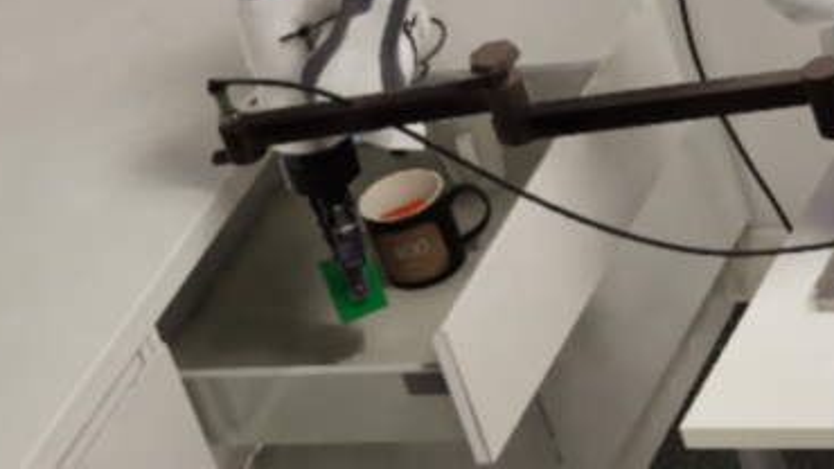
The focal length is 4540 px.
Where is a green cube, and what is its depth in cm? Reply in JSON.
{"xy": [350, 312], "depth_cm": 447.9}
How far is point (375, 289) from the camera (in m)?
4.47
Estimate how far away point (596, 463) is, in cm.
522.6
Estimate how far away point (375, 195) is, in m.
4.64
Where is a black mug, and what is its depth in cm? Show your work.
Location: (427, 240)
Opposite edges: (374, 246), (488, 199)
Apparent size = √((488 - 374)² + (246 - 199)²) = 123 px
True size ≈ 12.6 cm
Distance = focal length × true size / apparent size = 4540 × 12.6 / 123 = 465.1 cm
